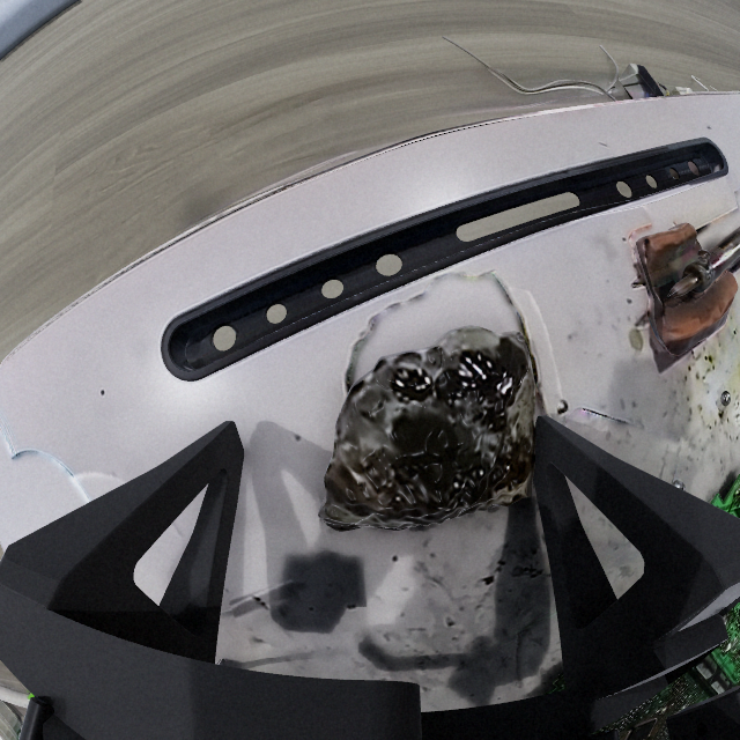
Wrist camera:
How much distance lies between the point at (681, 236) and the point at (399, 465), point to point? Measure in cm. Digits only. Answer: 13.6
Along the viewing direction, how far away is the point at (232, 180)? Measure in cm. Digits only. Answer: 38.9
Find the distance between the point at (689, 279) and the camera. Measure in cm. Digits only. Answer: 10.0
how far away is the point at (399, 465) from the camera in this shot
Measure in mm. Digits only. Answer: 96
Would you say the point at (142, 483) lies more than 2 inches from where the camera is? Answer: Yes.
